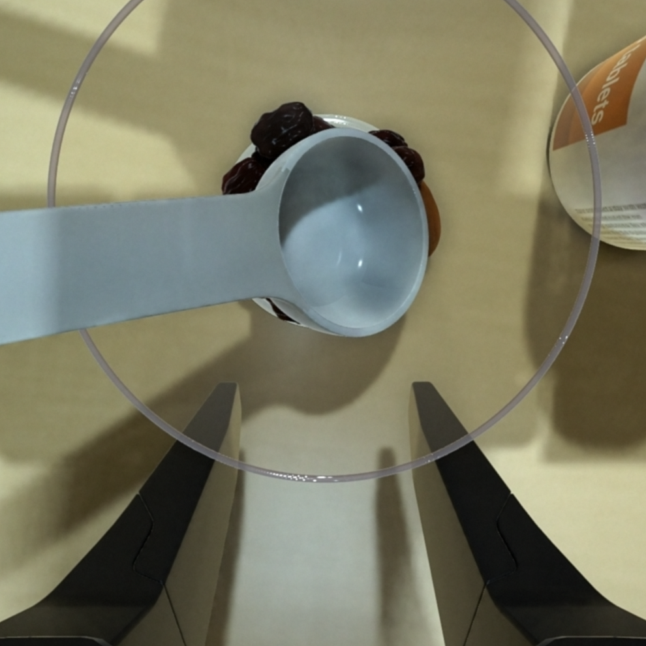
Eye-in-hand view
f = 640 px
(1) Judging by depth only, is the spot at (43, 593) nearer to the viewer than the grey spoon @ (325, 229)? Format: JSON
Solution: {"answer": false}
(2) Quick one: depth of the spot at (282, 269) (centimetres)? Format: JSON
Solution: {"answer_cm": 12.4}
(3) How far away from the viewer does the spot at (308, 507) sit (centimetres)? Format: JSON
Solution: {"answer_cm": 18.1}
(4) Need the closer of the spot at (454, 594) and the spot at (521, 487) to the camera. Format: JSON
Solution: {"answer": "spot at (454, 594)"}
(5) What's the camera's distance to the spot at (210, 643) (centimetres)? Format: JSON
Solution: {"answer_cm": 18.7}
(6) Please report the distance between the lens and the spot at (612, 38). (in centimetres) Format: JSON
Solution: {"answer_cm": 16.3}
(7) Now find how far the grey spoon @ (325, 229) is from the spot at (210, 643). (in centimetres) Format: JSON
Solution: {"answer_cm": 12.6}
